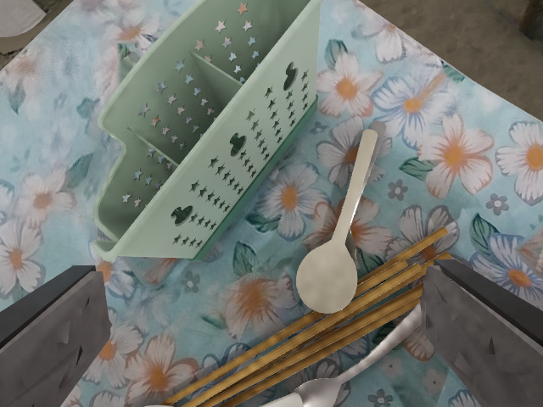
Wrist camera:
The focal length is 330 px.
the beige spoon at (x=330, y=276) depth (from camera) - 28.5 centimetres
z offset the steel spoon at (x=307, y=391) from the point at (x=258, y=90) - 8.1 centimetres
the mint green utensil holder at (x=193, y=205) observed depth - 22.3 centimetres
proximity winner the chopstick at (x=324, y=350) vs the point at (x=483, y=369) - the point at (x=483, y=369)
